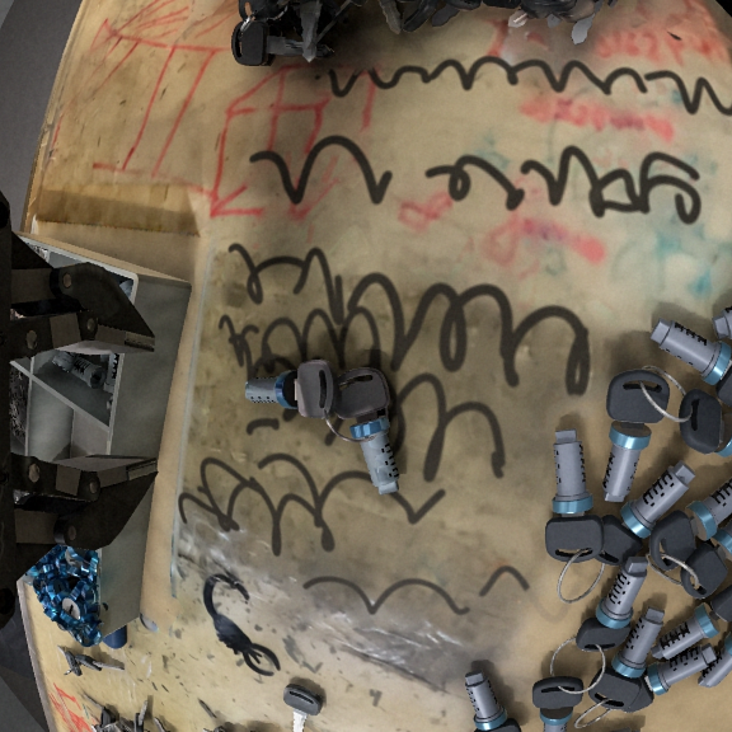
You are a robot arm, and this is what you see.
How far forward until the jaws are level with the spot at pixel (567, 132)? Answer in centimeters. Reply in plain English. Ignoring sideways offset, the spot at pixel (567, 132) is ahead of the fingertips along the tool axis by 2.1 centimeters.
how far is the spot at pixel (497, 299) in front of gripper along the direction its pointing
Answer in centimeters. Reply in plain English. Looking down the gripper's axis, the fingertips are behind the spot at pixel (497, 299) by 4.2 centimeters.
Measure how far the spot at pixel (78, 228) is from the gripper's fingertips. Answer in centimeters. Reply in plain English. From the fingertips, the distance to the spot at pixel (78, 228) comes to 20.2 centimeters.
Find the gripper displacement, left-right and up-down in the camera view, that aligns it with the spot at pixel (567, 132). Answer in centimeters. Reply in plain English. Getting the TCP in line with the spot at pixel (567, 132) takes 17.5 centimeters to the right and 11.3 centimeters up.
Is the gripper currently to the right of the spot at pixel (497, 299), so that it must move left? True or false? False
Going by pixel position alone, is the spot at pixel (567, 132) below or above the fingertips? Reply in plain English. The spot at pixel (567, 132) appears above the fingertips in the photo.
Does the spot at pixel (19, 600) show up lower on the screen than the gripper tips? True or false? True.
